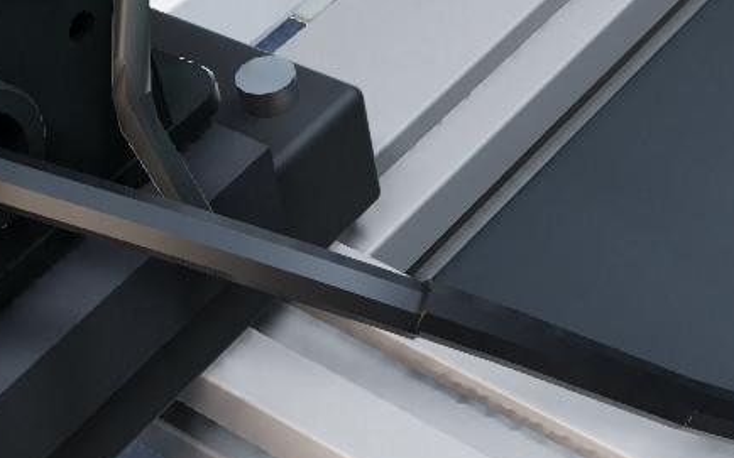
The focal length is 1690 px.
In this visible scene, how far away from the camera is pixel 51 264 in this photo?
0.20 m

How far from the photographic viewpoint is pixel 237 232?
179 mm

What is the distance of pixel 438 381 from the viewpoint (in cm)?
22.7

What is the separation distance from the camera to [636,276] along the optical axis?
263mm

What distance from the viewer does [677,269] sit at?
0.864 ft

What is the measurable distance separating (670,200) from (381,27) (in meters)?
0.06

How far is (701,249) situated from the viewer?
26.6 cm

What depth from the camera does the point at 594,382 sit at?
0.19 metres

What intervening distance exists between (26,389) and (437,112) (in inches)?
3.69

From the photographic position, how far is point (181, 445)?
0.25m

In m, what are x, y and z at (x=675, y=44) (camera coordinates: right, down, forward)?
(0.055, -0.033, 0.303)

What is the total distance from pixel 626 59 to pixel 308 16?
1.33 meters

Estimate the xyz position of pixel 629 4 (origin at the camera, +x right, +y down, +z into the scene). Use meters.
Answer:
(0.044, -0.038, 0.283)

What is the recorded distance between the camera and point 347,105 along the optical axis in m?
0.23

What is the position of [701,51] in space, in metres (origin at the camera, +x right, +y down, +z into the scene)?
(0.059, -0.032, 0.301)
